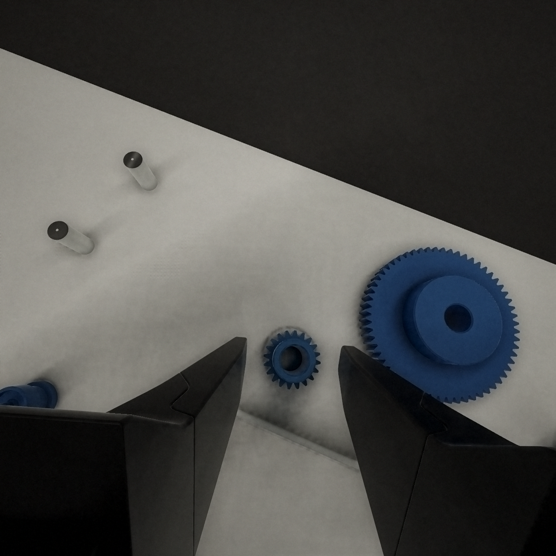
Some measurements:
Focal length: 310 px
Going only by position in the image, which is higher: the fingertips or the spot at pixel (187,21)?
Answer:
The spot at pixel (187,21).
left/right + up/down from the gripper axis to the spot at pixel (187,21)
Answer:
Left: 5.9 cm and up: 14.9 cm.
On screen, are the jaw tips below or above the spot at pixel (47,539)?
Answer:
Above.
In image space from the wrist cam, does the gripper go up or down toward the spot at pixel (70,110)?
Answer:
Up.
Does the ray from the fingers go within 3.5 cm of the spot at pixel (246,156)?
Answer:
No.
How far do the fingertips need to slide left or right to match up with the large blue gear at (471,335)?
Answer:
Right: 6.6 cm.
